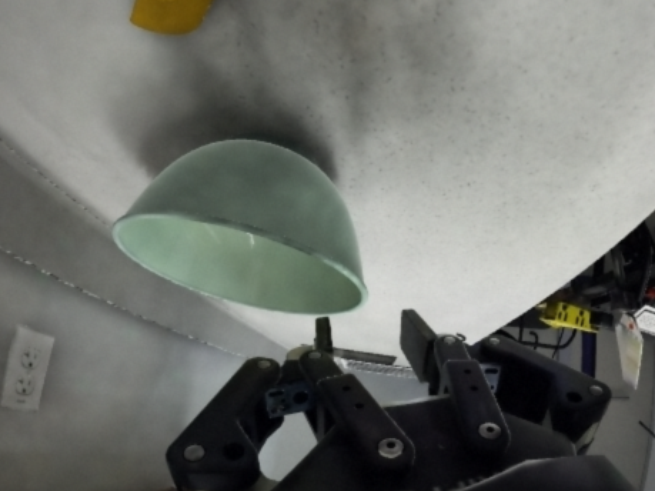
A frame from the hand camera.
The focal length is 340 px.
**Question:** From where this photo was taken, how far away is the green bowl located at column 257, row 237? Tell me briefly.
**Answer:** Roughly 11.3 in from the viewpoint.

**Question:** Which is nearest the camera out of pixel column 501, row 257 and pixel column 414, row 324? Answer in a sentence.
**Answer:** I'd say pixel column 414, row 324.

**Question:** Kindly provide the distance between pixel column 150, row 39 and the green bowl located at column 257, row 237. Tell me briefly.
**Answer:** roughly 7.2 in

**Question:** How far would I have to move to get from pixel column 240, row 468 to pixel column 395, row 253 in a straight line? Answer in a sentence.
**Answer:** It comes to 11.7 in.

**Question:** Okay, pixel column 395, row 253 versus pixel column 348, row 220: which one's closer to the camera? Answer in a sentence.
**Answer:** Pixel column 348, row 220 is nearer the lens.

